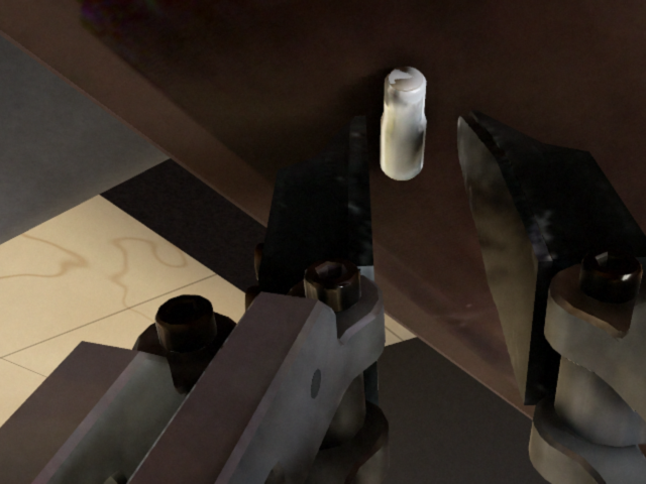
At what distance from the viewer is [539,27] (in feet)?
0.40

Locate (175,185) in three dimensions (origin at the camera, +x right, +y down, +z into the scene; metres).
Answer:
(-0.180, -0.069, 0.889)

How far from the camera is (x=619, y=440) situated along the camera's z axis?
0.07 m

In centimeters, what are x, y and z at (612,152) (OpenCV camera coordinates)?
(5.8, -1.8, 14.7)

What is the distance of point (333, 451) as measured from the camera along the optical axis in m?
0.07

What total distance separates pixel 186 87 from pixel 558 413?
0.09 metres

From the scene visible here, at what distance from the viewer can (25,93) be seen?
1.306ft

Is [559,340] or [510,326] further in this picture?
[510,326]

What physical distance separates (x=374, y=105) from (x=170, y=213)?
82.7 centimetres

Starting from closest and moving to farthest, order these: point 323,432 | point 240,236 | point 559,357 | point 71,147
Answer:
point 323,432
point 559,357
point 71,147
point 240,236

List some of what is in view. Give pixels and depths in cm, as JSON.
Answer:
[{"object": "small white cylinder", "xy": [400, 81], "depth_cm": 12.4}]

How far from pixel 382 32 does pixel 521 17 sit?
23 millimetres

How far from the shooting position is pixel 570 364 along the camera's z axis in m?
0.07

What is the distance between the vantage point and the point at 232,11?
11.9 centimetres

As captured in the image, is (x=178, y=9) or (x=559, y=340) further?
(x=178, y=9)

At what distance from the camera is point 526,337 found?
0.08m

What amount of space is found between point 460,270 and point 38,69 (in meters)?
0.29

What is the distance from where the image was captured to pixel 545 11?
0.12 m
